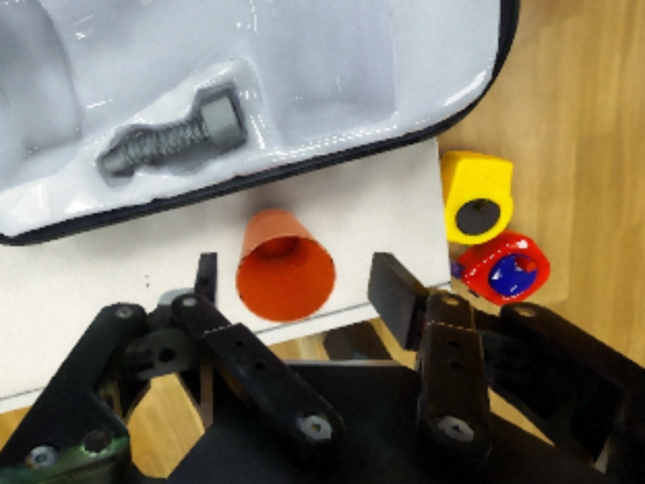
Prompt: Compare the grey toy bolt seen at (211, 116) with the orange cup seen at (296, 284): which one is closer to the camera? Reply in plain English.
Response: The grey toy bolt is closer to the camera.

Prompt: I need to know which of the surface at (433, 201) and the surface at (75, 67) is farther from the camera. Reply in plain English.
Response: The surface at (433, 201) is more distant.

Prompt: Please give distance of the surface at (81, 13) from the surface at (75, 67). Give it in centimeters. Reply in plain English.
Response: I get 2 centimetres.

Prompt: Is the surface at (69, 154) nearer than 8 centimetres to the camera or not?
Response: no

Prompt: Compute the depth of the surface at (311, 69) in camera coordinates. Give it in centimeters. Reply in plain English.
Response: It's roughly 16 centimetres from the lens.

Prompt: Compare the depth of the surface at (81, 13) and the surface at (91, 282); which is closer to the camera? Reply in plain English.
Response: The surface at (81, 13), it seems.

Prompt: Estimate the camera's range to the surface at (513, 427). Give it in centimeters. Reply in plain English.
Response: Estimated at 9 centimetres.

